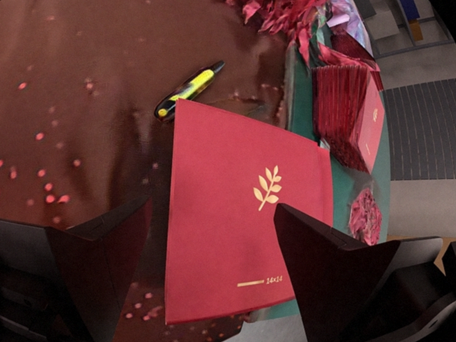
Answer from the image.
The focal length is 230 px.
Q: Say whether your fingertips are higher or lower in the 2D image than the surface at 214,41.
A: Lower
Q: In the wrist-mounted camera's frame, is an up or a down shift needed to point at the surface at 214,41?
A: up
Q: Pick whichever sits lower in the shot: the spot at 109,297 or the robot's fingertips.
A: The spot at 109,297
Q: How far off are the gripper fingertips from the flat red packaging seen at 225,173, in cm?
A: 3.6
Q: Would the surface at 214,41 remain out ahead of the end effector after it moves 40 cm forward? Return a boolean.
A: False
